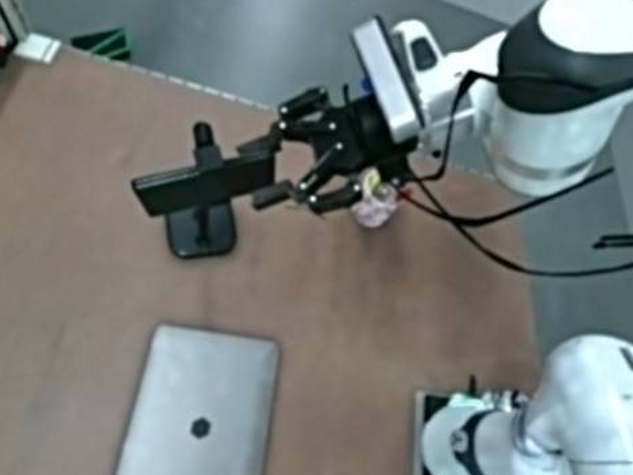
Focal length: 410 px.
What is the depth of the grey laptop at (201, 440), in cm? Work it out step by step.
True span ≈ 21.2 cm
Edges: (128, 430), (264, 450)
Span in pixels = √((264 − 128)² + (450 − 430)²) = 137 px
Depth = focal length × true span ÷ span in pixels = 410 × 21.2 ÷ 137 = 63.4 cm
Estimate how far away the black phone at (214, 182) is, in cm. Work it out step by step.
True span ≈ 15.4 cm
Edges: (137, 199), (275, 169)
Span in pixels = √((275 − 137)² + (199 − 169)²) = 141 px
Depth = focal length × true span ÷ span in pixels = 410 × 15.4 ÷ 141 = 44.8 cm
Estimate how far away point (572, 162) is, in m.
0.348
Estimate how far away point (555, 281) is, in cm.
191.8
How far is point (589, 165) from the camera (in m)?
0.367
